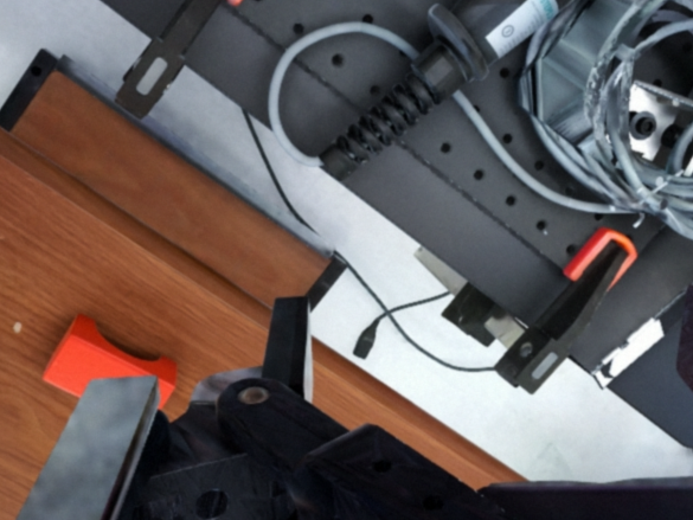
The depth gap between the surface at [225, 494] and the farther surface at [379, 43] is 27.0 centimeters.
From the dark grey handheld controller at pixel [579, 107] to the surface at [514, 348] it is 14.7 centimeters.
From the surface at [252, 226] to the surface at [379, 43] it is 74.3 centimeters.
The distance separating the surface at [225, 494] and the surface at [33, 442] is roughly 34.1 centimeters.
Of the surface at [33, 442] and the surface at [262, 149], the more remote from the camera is the surface at [262, 149].
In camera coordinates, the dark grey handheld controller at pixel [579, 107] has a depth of 37.4 centimeters.
